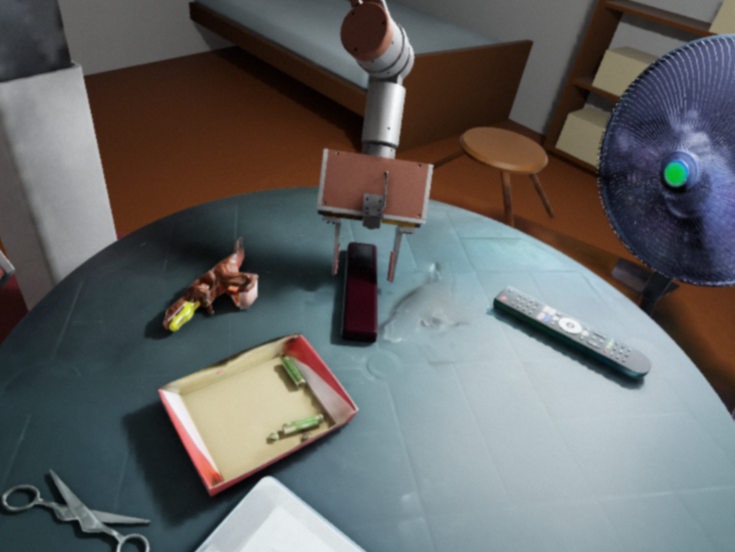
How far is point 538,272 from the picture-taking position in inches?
32.74

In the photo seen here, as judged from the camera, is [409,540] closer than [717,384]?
Yes

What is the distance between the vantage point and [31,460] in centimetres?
48.0

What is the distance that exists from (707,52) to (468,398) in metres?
0.752

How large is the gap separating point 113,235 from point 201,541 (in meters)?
0.702

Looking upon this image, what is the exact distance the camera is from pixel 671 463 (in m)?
0.576

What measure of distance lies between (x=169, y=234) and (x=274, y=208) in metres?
0.179

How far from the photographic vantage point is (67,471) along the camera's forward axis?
1.564 feet

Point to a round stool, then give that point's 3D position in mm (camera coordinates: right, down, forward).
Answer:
(506,151), at (498, -446, 1797)

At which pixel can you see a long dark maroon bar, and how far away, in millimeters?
[362,331], 645 millimeters

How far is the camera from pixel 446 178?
2.576m

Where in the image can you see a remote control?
(634,366)

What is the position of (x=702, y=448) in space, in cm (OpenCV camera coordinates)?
(40.3, 20.7, 59.9)

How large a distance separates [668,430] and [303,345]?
1.507 feet

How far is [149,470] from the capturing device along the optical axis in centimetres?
48.8

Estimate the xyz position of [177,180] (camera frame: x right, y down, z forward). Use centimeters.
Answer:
(-82.2, -41.7, 220.1)

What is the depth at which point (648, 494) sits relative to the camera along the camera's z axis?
54.1 cm

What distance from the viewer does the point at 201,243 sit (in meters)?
0.765

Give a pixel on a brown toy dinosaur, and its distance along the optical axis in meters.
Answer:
[201,289], 0.650 meters

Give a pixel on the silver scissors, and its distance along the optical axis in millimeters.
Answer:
[67,513], 445 millimeters

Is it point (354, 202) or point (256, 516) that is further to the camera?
point (354, 202)

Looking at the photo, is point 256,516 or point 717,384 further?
point 717,384
